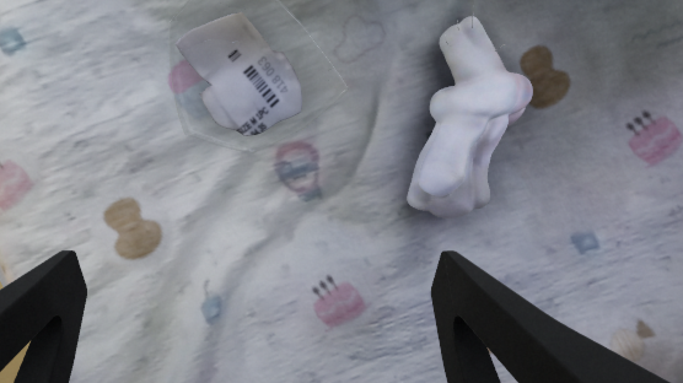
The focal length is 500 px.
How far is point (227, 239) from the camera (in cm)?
22.5
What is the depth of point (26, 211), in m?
0.206
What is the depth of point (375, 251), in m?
0.217
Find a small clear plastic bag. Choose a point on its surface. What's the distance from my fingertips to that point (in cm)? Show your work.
Where the fingertips would meet: at (258, 270), depth ≈ 11.7 cm
Small clear plastic bag: at (253, 104), depth ≈ 20.0 cm
Forward = object depth − fingertip depth = 20.0 − 11.7 = 8.3 cm
Right of the fingertips ≈ -0.4 cm
Down from the fingertips ≈ -5.6 cm
Distance = √(forward² + right² + down²) = √(8.3² + (-0.4)² + (-5.6)²) = 10.0 cm
